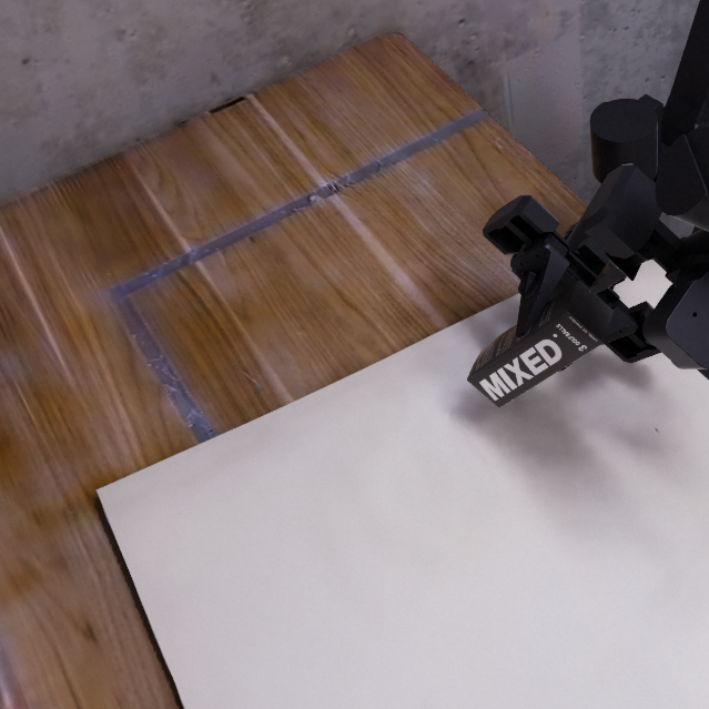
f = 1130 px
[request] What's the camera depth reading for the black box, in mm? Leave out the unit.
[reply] 956
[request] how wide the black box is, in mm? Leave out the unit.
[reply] 45
